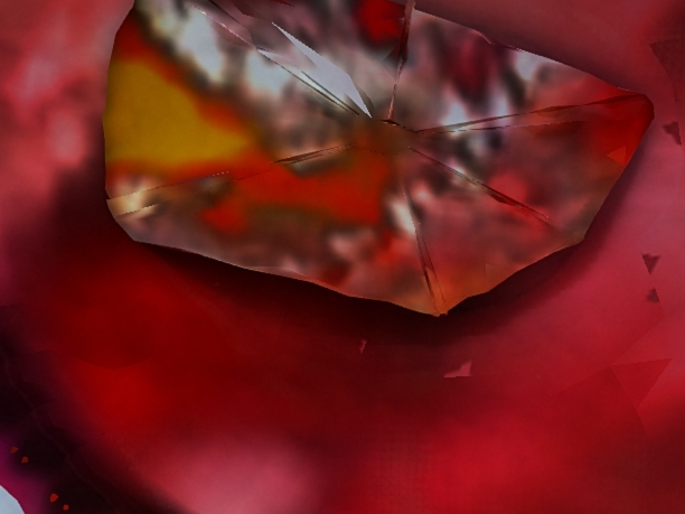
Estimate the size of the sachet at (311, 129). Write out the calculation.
Real size ≈ 8.5 cm
Edges: (107, 77), (602, 205)
Size in the image = √((602 − 107)² + (205 − 77)²) = 511 px
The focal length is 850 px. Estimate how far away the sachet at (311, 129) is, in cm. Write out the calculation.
Depth = focal length × real size ÷ size in the image = 850 × 8.5 ÷ 511 = 14.1 cm
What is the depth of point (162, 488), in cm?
11.2
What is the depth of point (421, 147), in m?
0.142
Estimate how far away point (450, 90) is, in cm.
14.4
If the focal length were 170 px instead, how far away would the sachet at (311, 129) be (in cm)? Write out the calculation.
Depth = focal length × real size ÷ size in the image = 170 × 8.5 ÷ 511 = 2.8 cm
